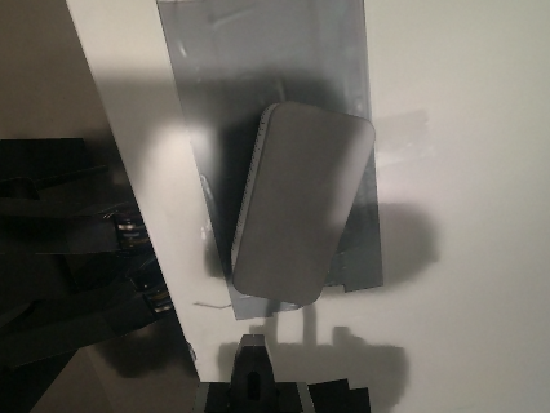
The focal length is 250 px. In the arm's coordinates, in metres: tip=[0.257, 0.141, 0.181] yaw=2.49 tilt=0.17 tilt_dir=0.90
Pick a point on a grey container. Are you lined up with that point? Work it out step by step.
Grey container: at (313, 149)
Where the gripper would land: (249, 279)
Gap right in the image ≈ 0.047 m
Gap up in the image ≈ 0.109 m
Image right, in the arm's axes = (cos(yaw), sin(yaw)) = (cos(2.49), sin(2.49)) = (-0.795, 0.606)
Image up, in the arm's axes = (-sin(yaw), cos(yaw)) = (-0.606, -0.795)
Move = gap right * image right + gap up * image up = 0.047 * (-0.795, 0.606) + 0.109 * (-0.606, -0.795) = (-0.103, -0.058) m
New position = tip + move = (0.257, 0.141) + (-0.103, -0.058) = (0.154, 0.083) m
Length of the move = sqrt((-0.103)^2 + (-0.058)^2) = 0.118 m
Lined up (within 0.02 m)? 0.118 >= 0.02, so no
